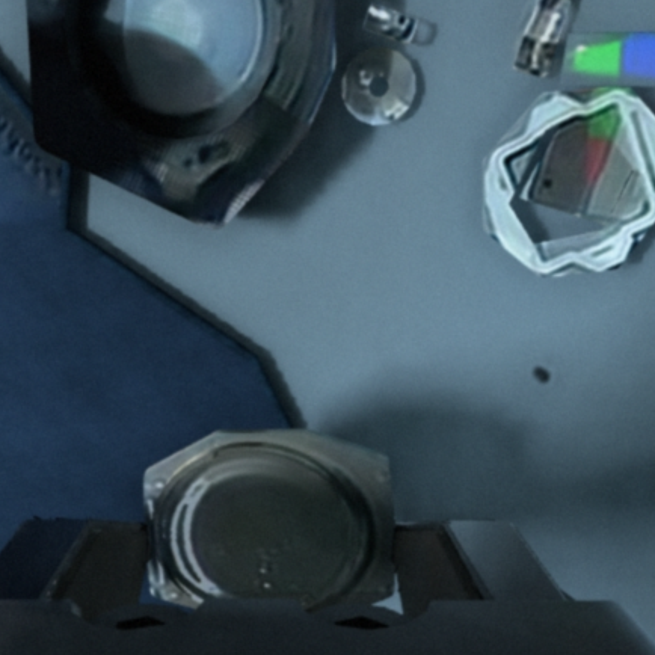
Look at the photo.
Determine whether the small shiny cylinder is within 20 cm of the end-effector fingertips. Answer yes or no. Yes
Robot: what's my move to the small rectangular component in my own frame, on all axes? 3.9 cm right, 7.2 cm up, 1.1 cm forward
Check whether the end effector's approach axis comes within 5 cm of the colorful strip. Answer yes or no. No
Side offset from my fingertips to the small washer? 1.9 cm right
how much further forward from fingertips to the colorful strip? 1.3 cm
